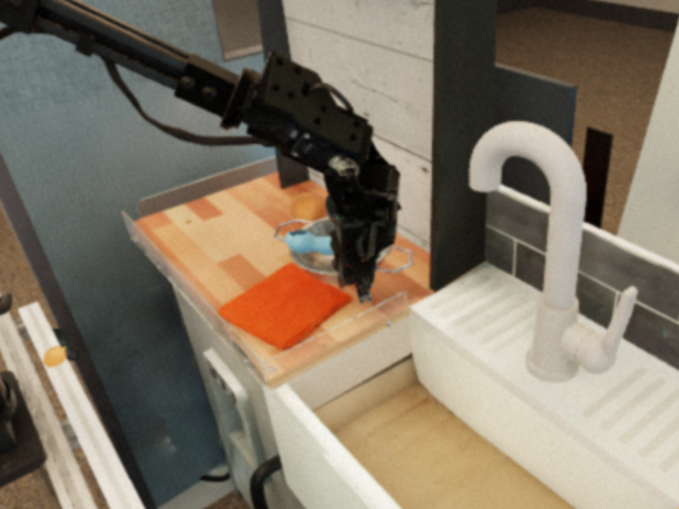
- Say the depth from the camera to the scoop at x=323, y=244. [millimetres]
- Roughly 603 mm
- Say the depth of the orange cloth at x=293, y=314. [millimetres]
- Roughly 659 mm
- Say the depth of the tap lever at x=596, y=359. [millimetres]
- Roughly 490 mm
